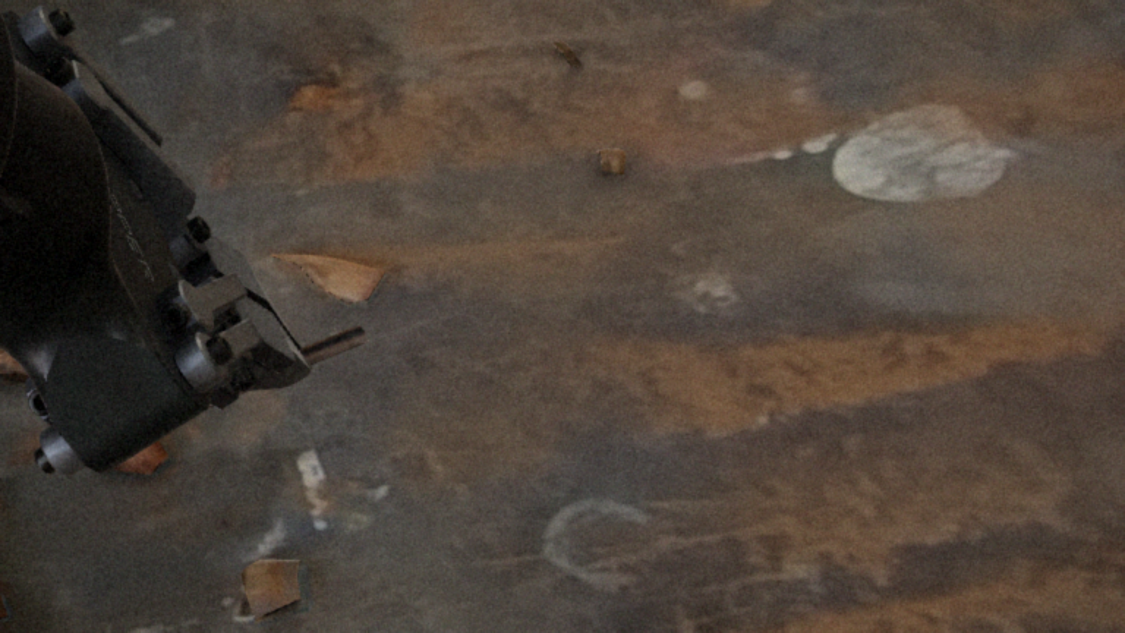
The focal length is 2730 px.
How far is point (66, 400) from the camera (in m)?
0.497
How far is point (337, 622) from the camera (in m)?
0.627
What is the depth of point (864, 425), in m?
0.666
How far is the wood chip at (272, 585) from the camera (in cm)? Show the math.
True size ≈ 1.2 cm
Edges: (246, 594), (297, 577)
Size in pixels = √((297 − 246)² + (594 − 577)²) = 54 px
Depth = focal length × true size / size in pixels = 2730 × 1.2 / 54 = 60.7 cm
